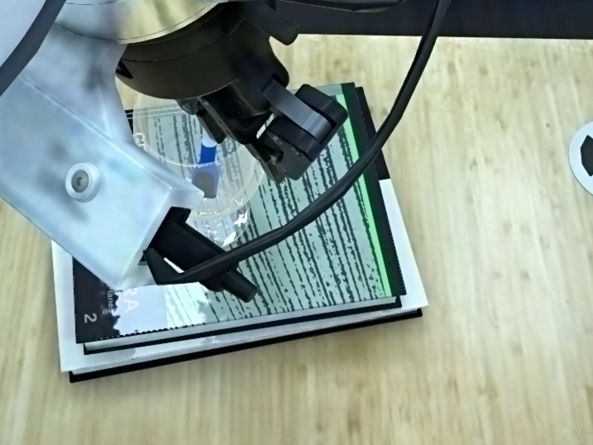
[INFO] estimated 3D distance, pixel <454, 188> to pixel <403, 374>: 17.7 cm.
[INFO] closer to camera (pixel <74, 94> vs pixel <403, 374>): Pixel <74, 94>.
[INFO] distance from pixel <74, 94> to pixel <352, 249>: 35.9 cm.
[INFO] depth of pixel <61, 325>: 56.8 cm.
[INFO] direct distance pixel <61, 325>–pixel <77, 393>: 5.4 cm.
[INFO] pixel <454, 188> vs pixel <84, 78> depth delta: 43.2 cm.
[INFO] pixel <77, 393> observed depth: 57.7 cm.
